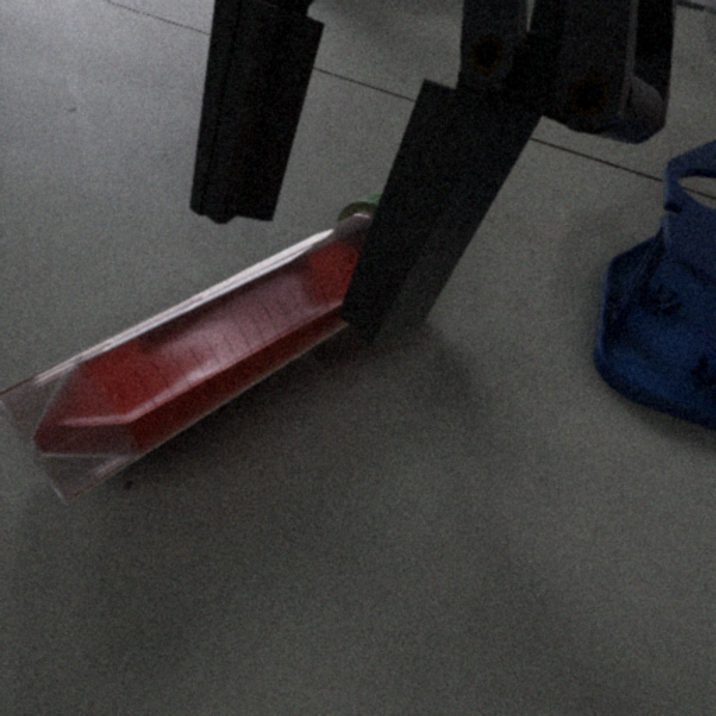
range to the point at column 302, row 478 = 13.4cm
the point at column 627, row 137 camera distance = 10.1cm
sensor-to-point at column 600, row 709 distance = 10.7cm
the red test tube at column 106, row 416 depth estimate = 11.2cm
the point at column 618, row 448 vs the point at column 299, row 202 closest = the point at column 618, row 448
